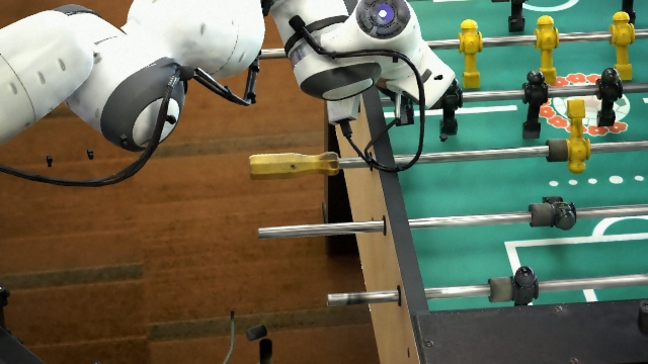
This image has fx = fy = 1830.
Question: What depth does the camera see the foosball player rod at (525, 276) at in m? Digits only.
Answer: 2.34

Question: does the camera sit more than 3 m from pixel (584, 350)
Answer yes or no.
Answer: No

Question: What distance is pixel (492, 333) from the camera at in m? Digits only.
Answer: 2.24

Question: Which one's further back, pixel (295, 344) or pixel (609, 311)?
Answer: pixel (295, 344)

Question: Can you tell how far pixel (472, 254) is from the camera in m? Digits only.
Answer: 2.55

